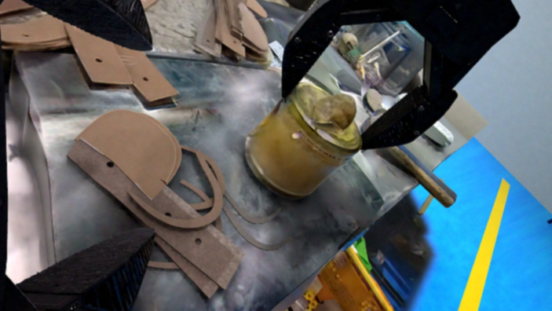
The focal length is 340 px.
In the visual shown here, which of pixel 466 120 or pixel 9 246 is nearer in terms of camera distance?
pixel 9 246

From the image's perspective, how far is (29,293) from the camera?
117mm

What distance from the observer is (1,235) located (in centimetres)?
7.2

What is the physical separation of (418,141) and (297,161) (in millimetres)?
510

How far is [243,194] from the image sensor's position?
29.9cm

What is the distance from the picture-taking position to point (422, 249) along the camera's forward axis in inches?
72.37

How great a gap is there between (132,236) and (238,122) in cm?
20.4

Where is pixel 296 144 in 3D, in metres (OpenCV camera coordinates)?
(0.017, -0.009, 0.281)

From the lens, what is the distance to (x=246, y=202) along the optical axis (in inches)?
11.60

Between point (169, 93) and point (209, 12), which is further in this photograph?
point (209, 12)

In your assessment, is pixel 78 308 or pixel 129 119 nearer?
pixel 78 308

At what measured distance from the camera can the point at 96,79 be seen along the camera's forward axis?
0.882ft

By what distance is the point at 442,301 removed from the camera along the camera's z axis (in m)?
1.646

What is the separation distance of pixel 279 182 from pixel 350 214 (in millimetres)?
113

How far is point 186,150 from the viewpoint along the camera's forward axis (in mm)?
286

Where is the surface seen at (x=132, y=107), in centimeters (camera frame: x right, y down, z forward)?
(-12.0, -4.0, 28.5)

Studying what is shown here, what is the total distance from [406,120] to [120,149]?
231mm
